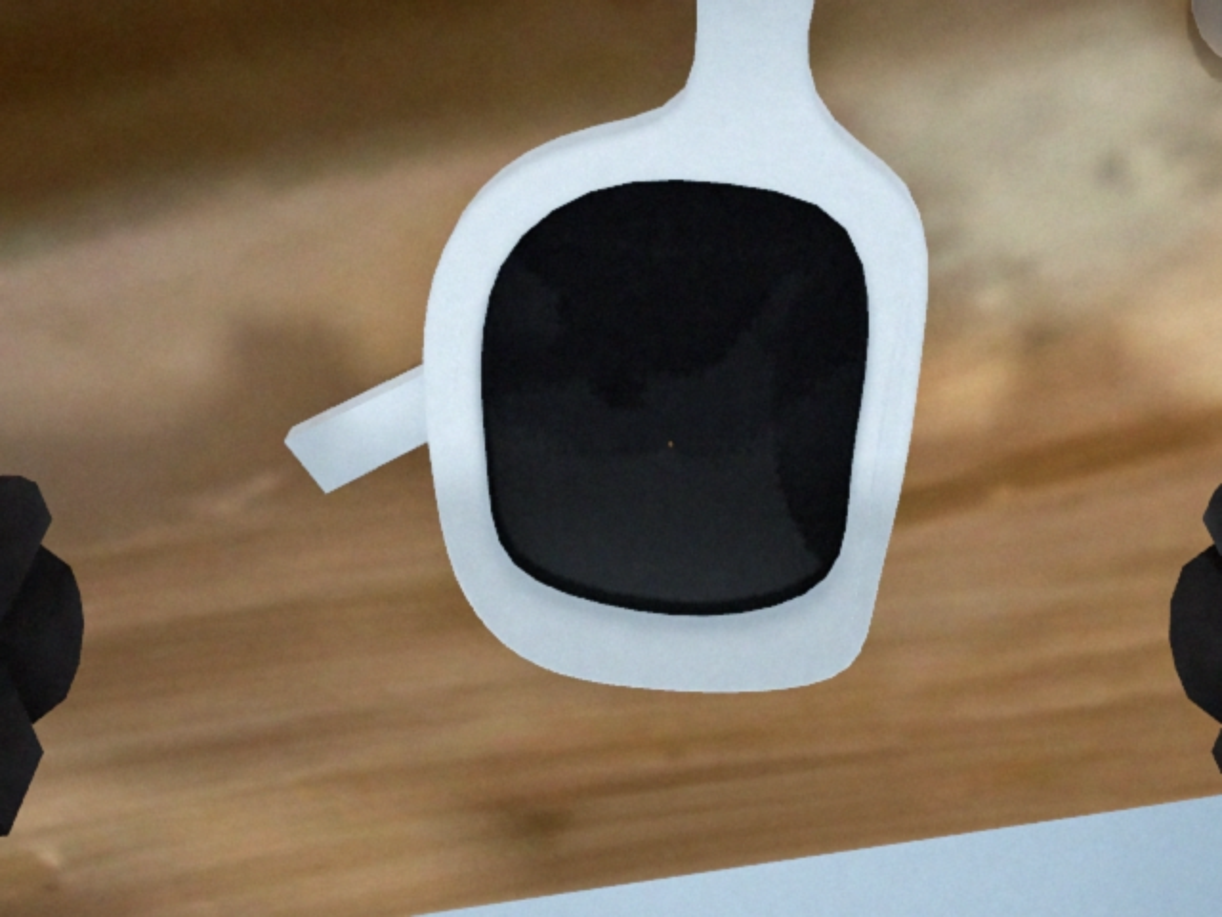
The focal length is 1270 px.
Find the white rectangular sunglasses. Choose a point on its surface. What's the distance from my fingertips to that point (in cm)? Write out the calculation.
Where the fingertips would meet: pixel (626, 530), depth: about 8.9 cm
White rectangular sunglasses: pixel (674, 564), depth: about 13.9 cm
Ahead = object depth - fingertip depth = 13.9 - 8.9 = 5.0 cm
Right of the fingertips: about 0.6 cm
Down from the fingertips: about 0.7 cm
Straight-line distance = sqrt(ahead^2 + right^2 + down^2) = sqrt(5.0^2 + 0.6^2 + 0.7^2) = 5.1 cm
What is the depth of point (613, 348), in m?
0.121
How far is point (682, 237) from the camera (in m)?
0.115
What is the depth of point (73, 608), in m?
0.090
